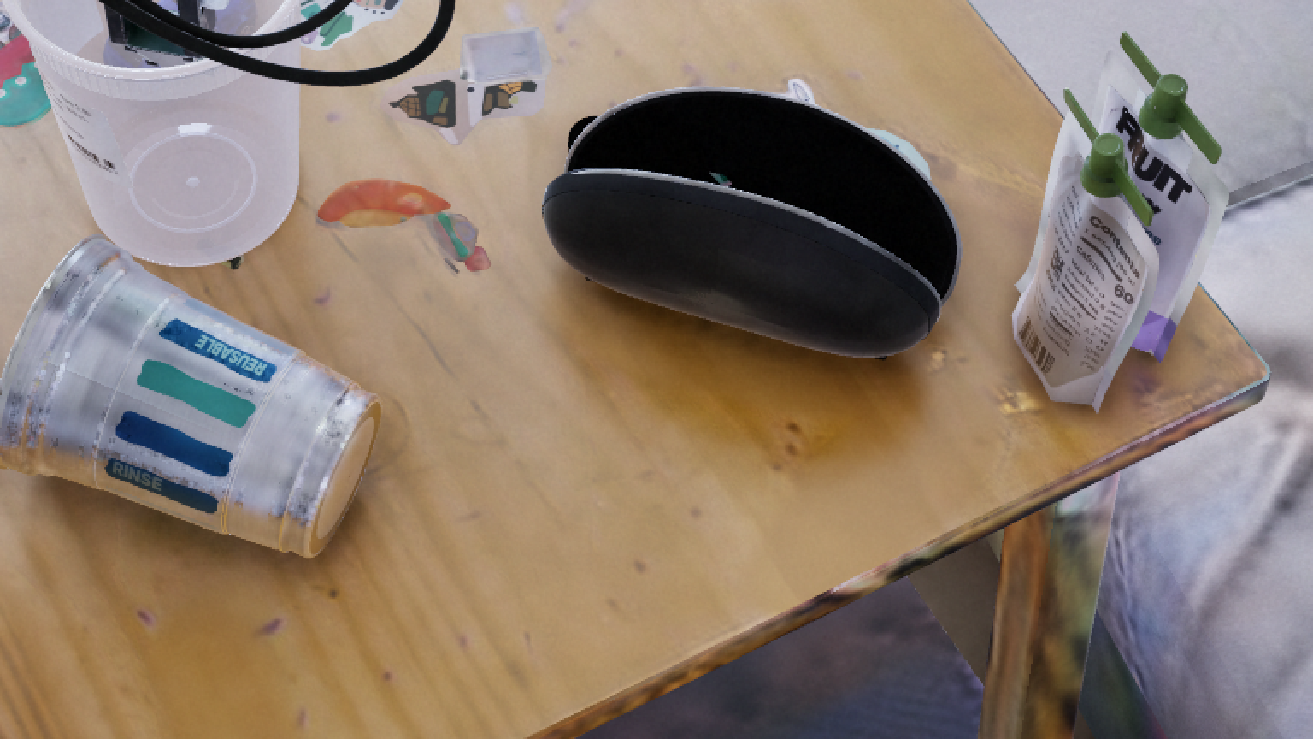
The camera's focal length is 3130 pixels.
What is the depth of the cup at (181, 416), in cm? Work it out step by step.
Physical size ≈ 13.9 cm
Edges: (17, 334), (351, 501)
Size in the image = √((351 - 17)² + (501 - 334)²) = 373 px
Distance = focal length × physical size / size in the image = 3130 × 13.9 / 373 = 116.6 cm
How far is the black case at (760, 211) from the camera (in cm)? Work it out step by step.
Physical size ≈ 16.4 cm
Edges: (567, 156), (958, 268)
Size in the image = √((958 - 567)² + (268 - 156)²) = 407 px
Distance = focal length × physical size / size in the image = 3130 × 16.4 / 407 = 126.1 cm
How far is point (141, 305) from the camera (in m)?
1.148
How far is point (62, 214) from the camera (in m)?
1.275
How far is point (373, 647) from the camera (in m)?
1.162
